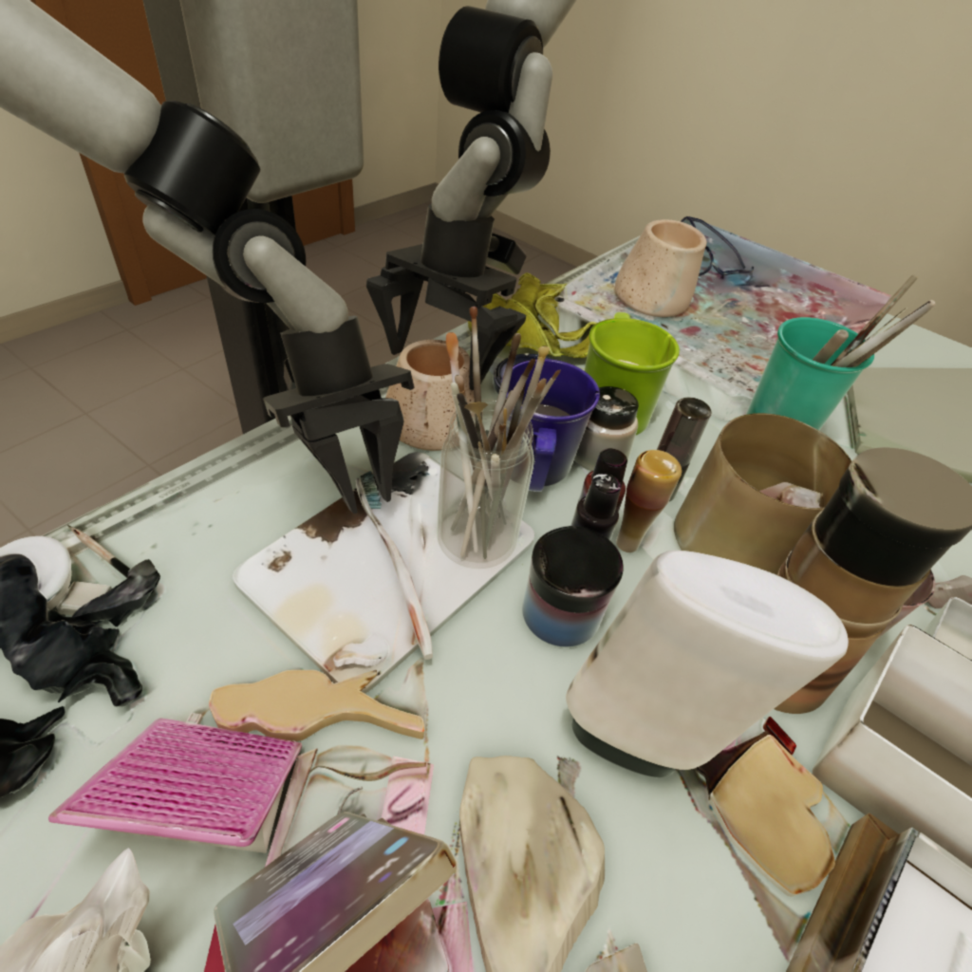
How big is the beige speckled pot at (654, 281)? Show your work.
Real size ≈ 12.4 cm
Edges: (645, 314), (676, 221)
Apparent size = √((676 − 645)² + (314 − 221)²) = 98 px
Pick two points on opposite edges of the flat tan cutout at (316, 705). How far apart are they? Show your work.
Real size ≈ 11.4 cm
Edges: (208, 705), (386, 705)
Apparent size = 386 − 208 = 178 px
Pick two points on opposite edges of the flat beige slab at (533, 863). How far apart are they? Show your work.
Real size ≈ 8.1 cm
Edges: (464, 863), (604, 863)
Apparent size = 604 − 464 = 140 px
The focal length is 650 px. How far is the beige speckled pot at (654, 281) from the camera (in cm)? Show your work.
Depth = focal length × real size / apparent size = 650 × 12.4 / 98 = 82.2 cm
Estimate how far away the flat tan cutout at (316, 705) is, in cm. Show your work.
Depth = focal length × real size / apparent size = 650 × 11.4 / 178 = 41.6 cm
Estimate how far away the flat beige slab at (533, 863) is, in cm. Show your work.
Depth = focal length × real size / apparent size = 650 × 8.1 / 140 = 37.6 cm
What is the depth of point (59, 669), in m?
0.418
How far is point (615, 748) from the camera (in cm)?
41.4
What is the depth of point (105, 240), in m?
2.042
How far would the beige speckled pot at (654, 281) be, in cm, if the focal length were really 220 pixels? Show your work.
Depth = focal length × real size / apparent size = 220 × 12.4 / 98 = 27.8 cm
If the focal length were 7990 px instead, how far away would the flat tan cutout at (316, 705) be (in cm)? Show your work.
Depth = focal length × real size / apparent size = 7990 × 11.4 / 178 = 511.7 cm
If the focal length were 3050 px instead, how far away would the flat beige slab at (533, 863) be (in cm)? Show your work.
Depth = focal length × real size / apparent size = 3050 × 8.1 / 140 = 176.5 cm
